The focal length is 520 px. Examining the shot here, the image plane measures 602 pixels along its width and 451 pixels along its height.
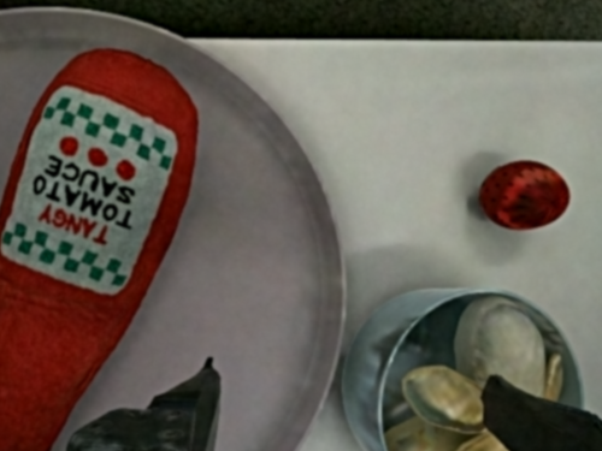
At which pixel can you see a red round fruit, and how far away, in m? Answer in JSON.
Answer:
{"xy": [521, 190], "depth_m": 0.295}

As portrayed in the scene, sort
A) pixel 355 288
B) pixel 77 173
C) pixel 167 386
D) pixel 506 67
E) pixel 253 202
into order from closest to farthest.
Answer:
pixel 77 173
pixel 167 386
pixel 253 202
pixel 355 288
pixel 506 67

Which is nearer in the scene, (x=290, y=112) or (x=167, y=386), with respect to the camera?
(x=167, y=386)

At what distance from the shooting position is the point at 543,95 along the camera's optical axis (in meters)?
0.35

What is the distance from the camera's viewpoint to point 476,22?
1.04 metres

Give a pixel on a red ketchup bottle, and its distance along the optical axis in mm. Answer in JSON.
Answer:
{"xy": [42, 268], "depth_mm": 186}

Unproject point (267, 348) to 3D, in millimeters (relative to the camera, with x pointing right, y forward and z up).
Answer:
(-18, 279, -66)

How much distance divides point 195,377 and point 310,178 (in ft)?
0.47

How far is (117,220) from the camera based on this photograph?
19.3 cm

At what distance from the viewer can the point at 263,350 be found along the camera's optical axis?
0.28m

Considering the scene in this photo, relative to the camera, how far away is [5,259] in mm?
188

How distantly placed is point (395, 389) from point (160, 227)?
17.0 cm

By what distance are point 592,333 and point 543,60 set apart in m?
0.18

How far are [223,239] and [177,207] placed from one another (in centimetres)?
6.2

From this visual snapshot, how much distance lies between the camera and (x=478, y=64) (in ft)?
1.11

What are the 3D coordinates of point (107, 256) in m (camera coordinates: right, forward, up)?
(-0.074, 0.194, -0.012)

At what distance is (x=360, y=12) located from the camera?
3.175ft

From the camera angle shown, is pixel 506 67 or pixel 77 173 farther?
pixel 506 67

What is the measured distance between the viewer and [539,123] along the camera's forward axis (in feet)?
1.15
